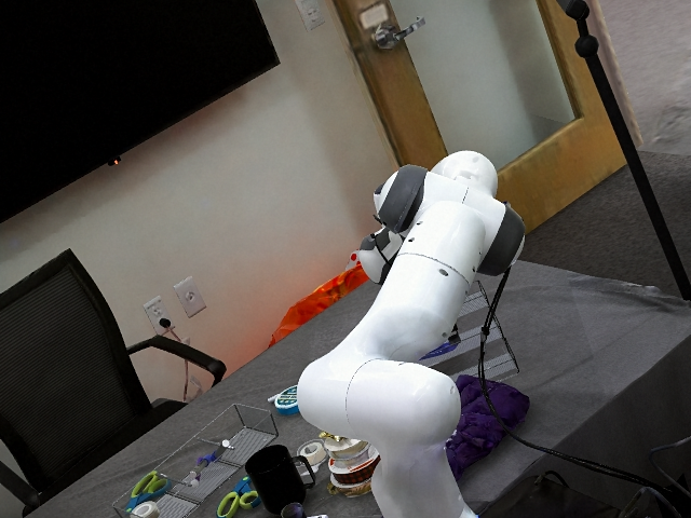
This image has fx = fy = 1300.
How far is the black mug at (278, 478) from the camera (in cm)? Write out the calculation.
Actual size ≈ 10.4 cm
Edge pixels: (255, 490), (308, 464)
Size in pixels = √((308 − 255)² + (490 − 464)²) = 59 px
Distance = focal length × actual size / size in pixels = 1300 × 10.4 / 59 = 229.2 cm
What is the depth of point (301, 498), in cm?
229.4
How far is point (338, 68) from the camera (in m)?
4.315
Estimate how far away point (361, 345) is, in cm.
172.4
